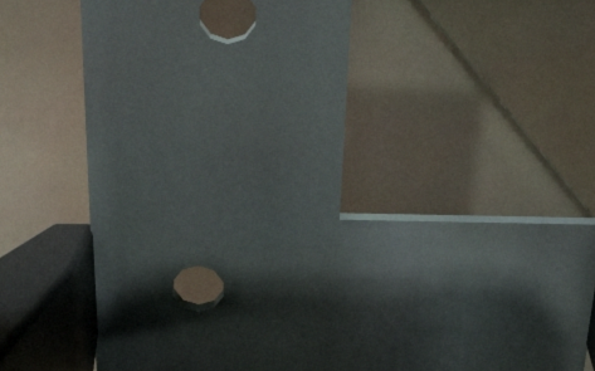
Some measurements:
<question>How far is the grey hinge leaf @ (172,88) from where the picture was taken? Use a full sentence.</question>
<answer>The grey hinge leaf @ (172,88) has a depth from the camera of 3.9 in.</answer>
<question>Which has the larger depth value, the point at (20,315) or the point at (537,343)? Use a full sentence.</question>
<answer>Of the point at (20,315) and the point at (537,343), the camera is farther from the point at (537,343).</answer>
<question>I'd like the distance from the camera to the point at (511,224). Use a full sentence.</question>
<answer>Looking through the camera, the point at (511,224) is about 4.2 in away.</answer>
